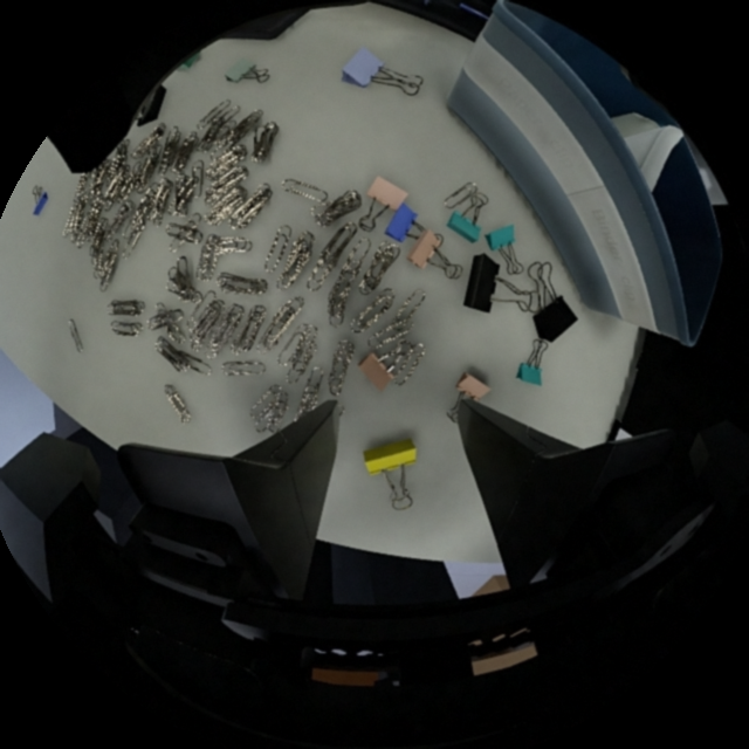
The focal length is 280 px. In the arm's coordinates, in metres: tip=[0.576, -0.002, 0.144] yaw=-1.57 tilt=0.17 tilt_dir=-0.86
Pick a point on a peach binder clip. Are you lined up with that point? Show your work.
Peach binder clip: at (375, 370)
Spot straight below the gripper: (379, 375)
Gap right in the image ≈ -0.003 m
Gap up in the image ≈ 0.003 m
Image right, in the arm's axes = (cos(yaw), sin(yaw)) = (cos(-1.57), sin(-1.57)) = (0.001, -1.000)
Image up, in the arm's axes = (-sin(yaw), cos(yaw)) = (1.000, 0.001)
Move = gap right × image right + gap up × image up = -0.003 × (0.001, -1.000) + 0.003 × (1.000, 0.001) = (0.003, 0.003) m
Goal = tip + move = (0.576, -0.002) + (0.003, 0.003) = (0.579, 0.001) m
Distance to move = √(0.003² + 0.003²) = 0.004 m
Lined up (within 0.02 m)? 0.004 < 0.02, so yes
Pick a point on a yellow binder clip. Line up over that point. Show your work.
Yellow binder clip: at (380, 461)
Spot straight below the gripper: (379, 375)
Gap right in the image ≈ 0.000 m
Gap up in the image ≈ -0.056 m
Image right, in the arm's axes = (cos(yaw), sin(yaw)) = (cos(-1.57), sin(-1.57)) = (0.001, -1.000)
Image up, in the arm's axes = (-sin(yaw), cos(yaw)) = (1.000, 0.001)
Move = gap right × image right + gap up × image up = 0.000 × (0.001, -1.000) + (-0.056) × (1.000, 0.001) = (-0.056, 0.000) m
Goal = tip + move = (0.576, -0.002) + (-0.056, 0.000) = (0.520, -0.002) m
Distance to move = √((-0.056)² + 0.000²) = 0.056 m
Lined up already (within 0.02 m)? 0.056 ≥ 0.02, so no
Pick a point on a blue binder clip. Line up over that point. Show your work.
Blue binder clip: at (396, 224)
Spot straight below the gripper: (379, 375)
Gap right in the image ≈ 0.009 m
Gap up in the image ≈ 0.088 m
Image right, in the arm's axes = (cos(yaw), sin(yaw)) = (cos(-1.57), sin(-1.57)) = (0.001, -1.000)
Image up, in the arm's axes = (-sin(yaw), cos(yaw)) = (1.000, 0.001)
Move = gap right × image right + gap up × image up = 0.009 × (0.001, -1.000) + 0.088 × (1.000, 0.001) = (0.088, -0.009) m
Goal = tip + move = (0.576, -0.002) + (0.088, -0.009) = (0.664, -0.011) m
Distance to move = √(0.088² + (-0.009)²) = 0.088 m
Lined up already (within 0.02 m)? 0.088 ≥ 0.02, so no
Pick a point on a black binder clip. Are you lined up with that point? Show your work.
Black binder clip: at (556, 325)
Spot straight below the gripper: (379, 375)
Gap right in the image ≈ 0.125 m
Gap up in the image ≈ 0.033 m
Image right, in the arm's axes = (cos(yaw), sin(yaw)) = (cos(-1.57), sin(-1.57)) = (0.001, -1.000)
Image up, in the arm's axes = (-sin(yaw), cos(yaw)) = (1.000, 0.001)
Move = gap right × image right + gap up × image up = 0.125 × (0.001, -1.000) + 0.033 × (1.000, 0.001) = (0.033, -0.125) m
Goal = tip + move = (0.576, -0.002) + (0.033, -0.125) = (0.609, -0.127) m
Distance to move = √(0.033² + (-0.125)²) = 0.129 m
Lined up (within 0.02 m)? 0.129 ≥ 0.02, so no
